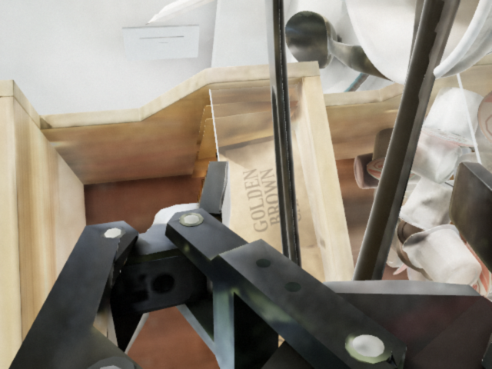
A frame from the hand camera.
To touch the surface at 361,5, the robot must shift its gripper 2 centimetres to the right, 5 centimetres up and 5 centimetres forward.
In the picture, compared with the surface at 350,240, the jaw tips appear higher.
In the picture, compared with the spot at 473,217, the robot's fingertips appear higher.
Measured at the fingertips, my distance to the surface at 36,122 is 15 centimetres.
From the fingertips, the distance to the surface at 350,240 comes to 23 centimetres.
